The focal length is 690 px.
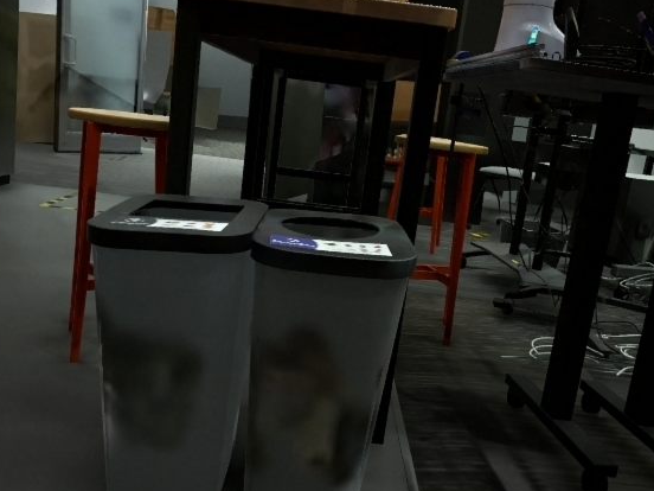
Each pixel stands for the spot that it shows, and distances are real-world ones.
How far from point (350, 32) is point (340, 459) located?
2.836ft

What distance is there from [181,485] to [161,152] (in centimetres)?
112.7

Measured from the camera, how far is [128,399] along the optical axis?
121.0cm

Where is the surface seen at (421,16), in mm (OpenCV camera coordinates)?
(196, -476, 1444)

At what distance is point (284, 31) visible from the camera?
146.7cm

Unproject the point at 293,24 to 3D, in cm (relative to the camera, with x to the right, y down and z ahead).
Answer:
(-7.1, -46.5, 146.4)

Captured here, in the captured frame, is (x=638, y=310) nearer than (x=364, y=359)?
No

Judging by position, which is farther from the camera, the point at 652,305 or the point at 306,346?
the point at 652,305

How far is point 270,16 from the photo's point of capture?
146.1cm

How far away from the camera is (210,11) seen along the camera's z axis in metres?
1.460

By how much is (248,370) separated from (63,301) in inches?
32.17

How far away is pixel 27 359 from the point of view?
6.171 ft

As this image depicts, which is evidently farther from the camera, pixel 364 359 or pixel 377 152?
pixel 377 152

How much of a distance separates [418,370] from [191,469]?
1071 millimetres

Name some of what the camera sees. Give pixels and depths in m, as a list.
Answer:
- stool (85, 209): 1.839 m
- grey recycling bin (322, 358): 1.166 m
- grey waste bin (162, 441): 1.233 m

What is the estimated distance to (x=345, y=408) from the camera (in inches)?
46.92

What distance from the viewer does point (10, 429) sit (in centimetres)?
150.2

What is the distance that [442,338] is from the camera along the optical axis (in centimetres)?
253.1
